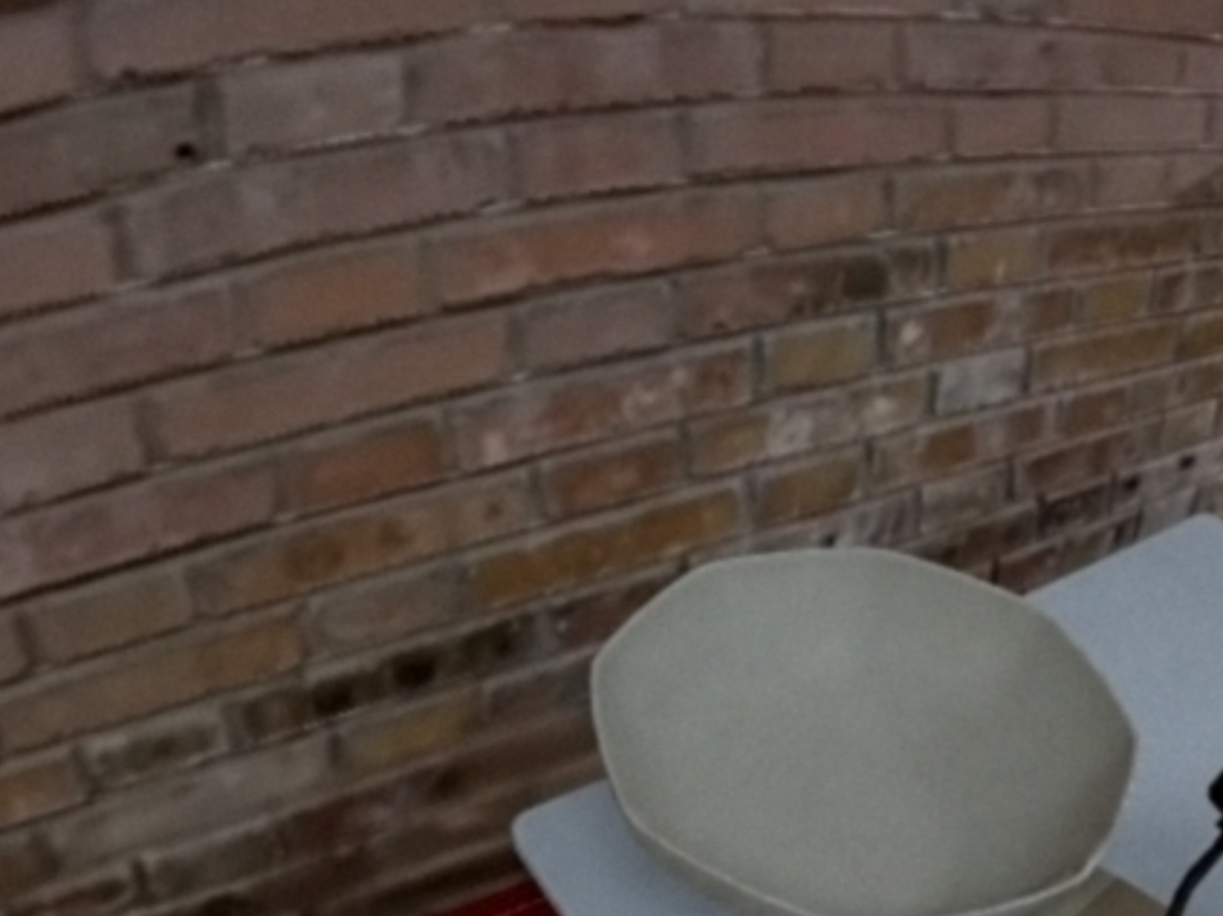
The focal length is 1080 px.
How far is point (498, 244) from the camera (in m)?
0.655
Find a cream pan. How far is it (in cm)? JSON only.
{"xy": [805, 726], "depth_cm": 68.6}
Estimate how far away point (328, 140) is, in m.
0.567
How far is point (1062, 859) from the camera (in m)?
0.545
